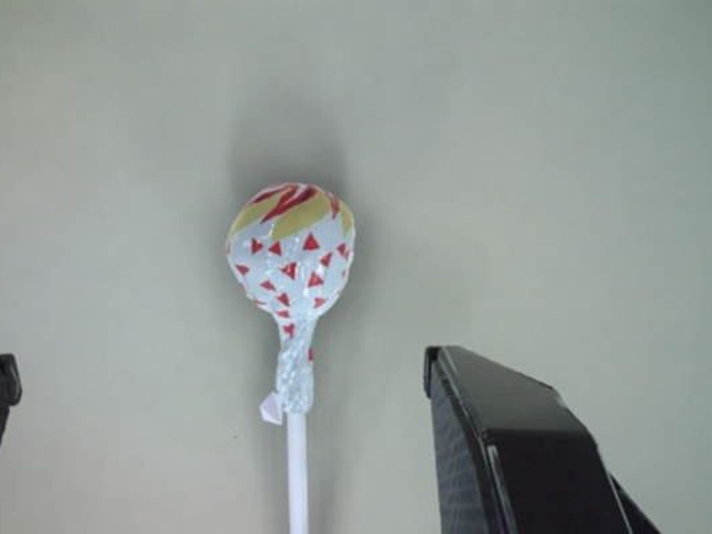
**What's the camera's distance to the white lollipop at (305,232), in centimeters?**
From the viewpoint of this photo, the white lollipop at (305,232) is 14.8 cm away.

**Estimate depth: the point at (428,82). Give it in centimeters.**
In this image, the depth of the point at (428,82) is roughly 17.4 cm.

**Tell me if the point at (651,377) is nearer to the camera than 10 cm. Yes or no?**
no

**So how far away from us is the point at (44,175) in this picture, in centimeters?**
From where the picture was taken, the point at (44,175) is about 17.5 cm away.

